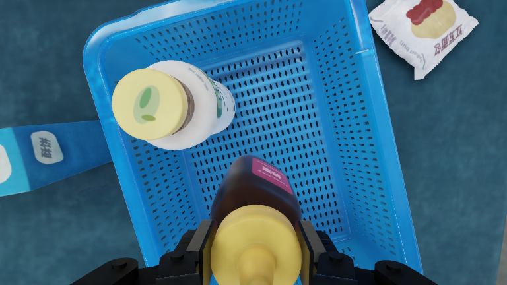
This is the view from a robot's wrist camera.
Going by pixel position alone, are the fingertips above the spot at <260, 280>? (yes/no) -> Yes
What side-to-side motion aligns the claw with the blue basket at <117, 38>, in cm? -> 13 centimetres to the left
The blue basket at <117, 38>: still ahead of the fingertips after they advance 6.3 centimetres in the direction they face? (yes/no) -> Yes
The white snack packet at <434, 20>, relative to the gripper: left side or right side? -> Right
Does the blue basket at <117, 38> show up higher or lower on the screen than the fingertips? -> Higher
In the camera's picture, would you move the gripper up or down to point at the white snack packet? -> Up
